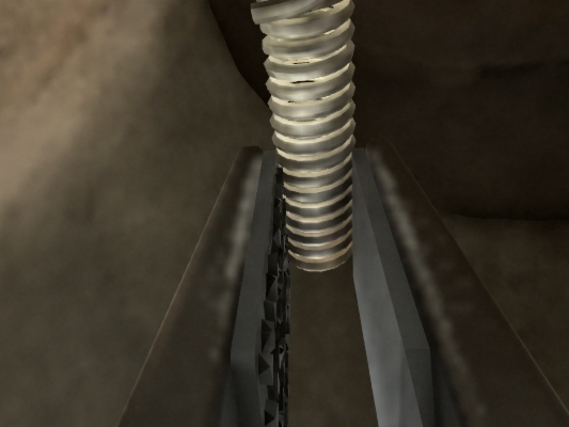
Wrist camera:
The tension spring located at (304, 22) lies at a distance from the point at (517, 111) of about 3.9 in.
The tension spring located at (304, 22) has a depth from the camera of 2.7 in.
The distance between the lens and the point at (175, 188) is 4.7 in.
The offset in depth of the point at (290, 179) relative to the point at (230, 232) is 0.9 in.
The point at (170, 210) sits 4.6 in from the camera.
In camera coordinates, the point at (175, 314) has a depth of 1.9 in.
